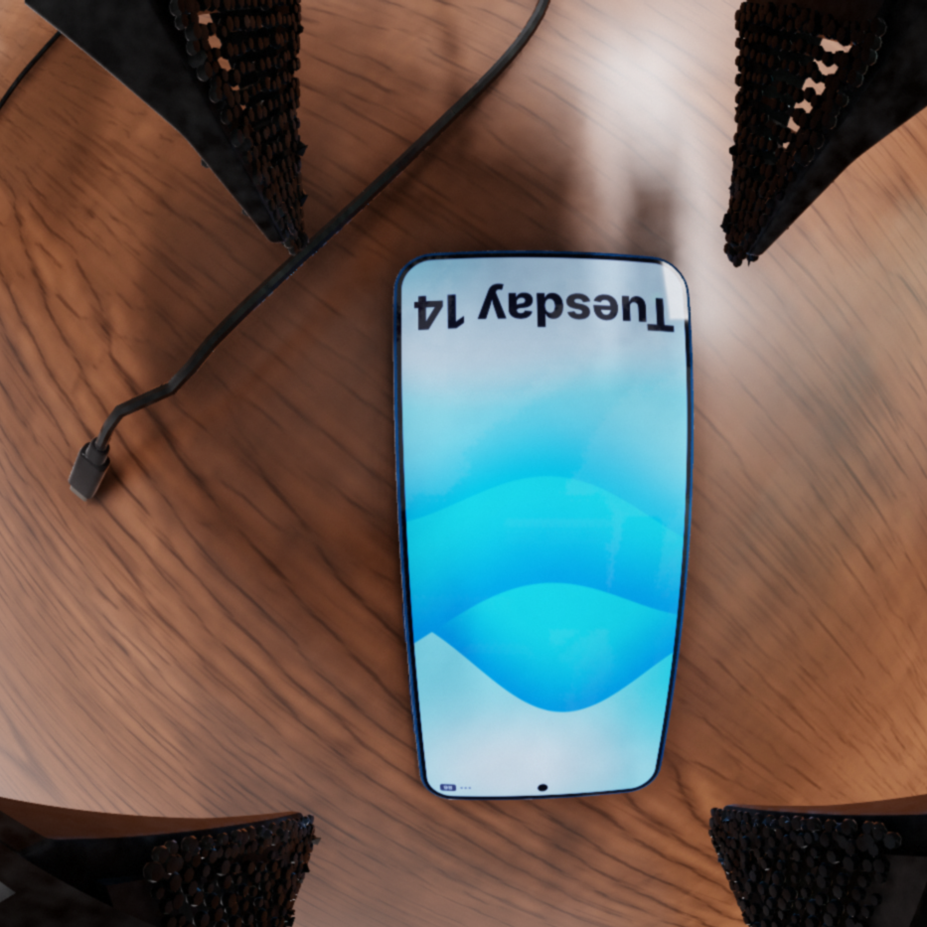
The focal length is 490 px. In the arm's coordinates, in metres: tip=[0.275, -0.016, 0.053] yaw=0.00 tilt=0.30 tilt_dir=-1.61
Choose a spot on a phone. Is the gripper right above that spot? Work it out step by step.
Phone: pixel (528, 614)
Spot straight below the gripper: (513, 750)
Gap right in the image ≈ 0.003 m
Gap up in the image ≈ 0.044 m
Image right, in the arm's axes = (cos(yaw), sin(yaw)) = (cos(0.00), sin(0.00)) = (1.000, 0.000)
Image up, in the arm's axes = (-sin(yaw), cos(yaw)) = (0.000, 1.000)
Move = gap right × image right + gap up × image up = 0.003 × (1.000, 0.000) + 0.044 × (0.000, 1.000) = (0.003, 0.044) m
Goal = tip + move = (0.275, -0.016) + (0.003, 0.044) = (0.278, 0.028) m
Distance to move = √(0.003² + 0.044²) = 0.044 m
Lined up (within 0.02 m)? 0.044 ≥ 0.02, so no
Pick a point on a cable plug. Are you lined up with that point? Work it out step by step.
Cable plug: pixel (86, 461)
Spot straight below the gripper: (513, 750)
Gap right in the image ≈ -0.127 m
Gap up in the image ≈ 0.088 m
Image right, in the arm's axes = (cos(yaw), sin(yaw)) = (cos(0.00), sin(0.00)) = (1.000, 0.000)
Image up, in the arm's axes = (-sin(yaw), cos(yaw)) = (0.000, 1.000)
Move = gap right × image right + gap up × image up = -0.127 × (1.000, 0.000) + 0.088 × (0.000, 1.000) = (-0.127, 0.088) m
Goal = tip + move = (0.275, -0.016) + (-0.127, 0.088) = (0.148, 0.072) m
Distance to move = √((-0.127)² + 0.088²) = 0.155 m
Lined up (within 0.02 m)? 0.155 ≥ 0.02, so no
